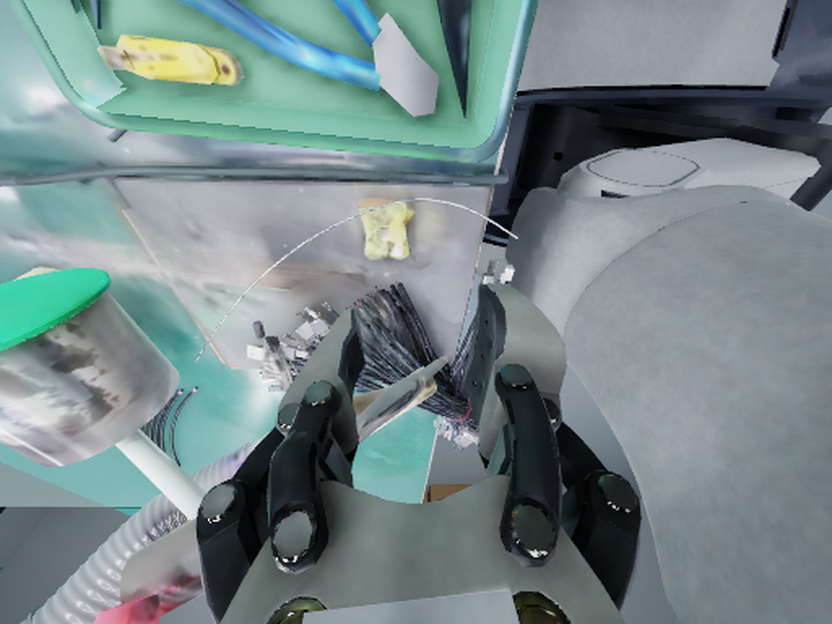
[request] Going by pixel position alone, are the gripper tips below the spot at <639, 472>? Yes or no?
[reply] no
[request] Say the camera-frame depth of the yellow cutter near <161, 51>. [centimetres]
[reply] approximately 14.0 cm
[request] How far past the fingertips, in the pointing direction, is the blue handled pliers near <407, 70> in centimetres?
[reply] approximately 9.2 cm
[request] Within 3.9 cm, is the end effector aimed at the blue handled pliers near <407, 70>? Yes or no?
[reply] no
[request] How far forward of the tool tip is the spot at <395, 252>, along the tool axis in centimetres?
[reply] approximately 8.8 cm
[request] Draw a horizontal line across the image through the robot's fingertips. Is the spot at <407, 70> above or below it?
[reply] above
